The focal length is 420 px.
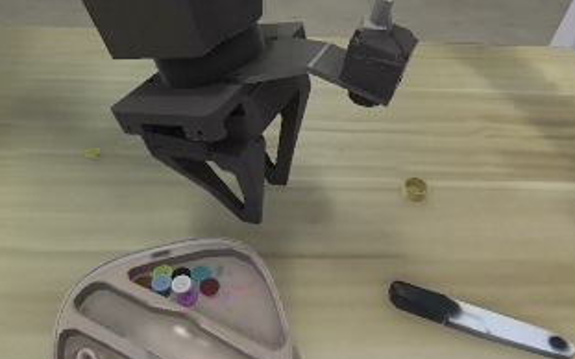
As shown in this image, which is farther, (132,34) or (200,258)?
(200,258)

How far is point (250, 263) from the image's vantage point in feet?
0.836

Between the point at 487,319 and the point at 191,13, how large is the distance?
238mm

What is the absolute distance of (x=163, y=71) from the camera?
0.210 metres

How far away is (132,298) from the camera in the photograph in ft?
0.756

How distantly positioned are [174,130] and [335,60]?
0.093 meters

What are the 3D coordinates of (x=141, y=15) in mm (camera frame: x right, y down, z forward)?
(-60, -67, 179)

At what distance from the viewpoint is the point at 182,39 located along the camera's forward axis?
0.177m

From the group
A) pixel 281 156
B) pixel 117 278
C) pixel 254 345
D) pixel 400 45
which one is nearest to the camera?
pixel 400 45

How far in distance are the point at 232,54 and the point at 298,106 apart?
0.060m

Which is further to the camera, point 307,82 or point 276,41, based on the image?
point 307,82

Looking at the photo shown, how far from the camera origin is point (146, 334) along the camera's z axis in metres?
0.222

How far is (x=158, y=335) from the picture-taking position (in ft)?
0.726

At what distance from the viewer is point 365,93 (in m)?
0.184

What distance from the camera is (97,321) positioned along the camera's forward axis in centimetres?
21.8

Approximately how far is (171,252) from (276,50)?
5.16 inches

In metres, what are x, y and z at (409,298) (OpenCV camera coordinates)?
(0.079, 0.077, 0.259)
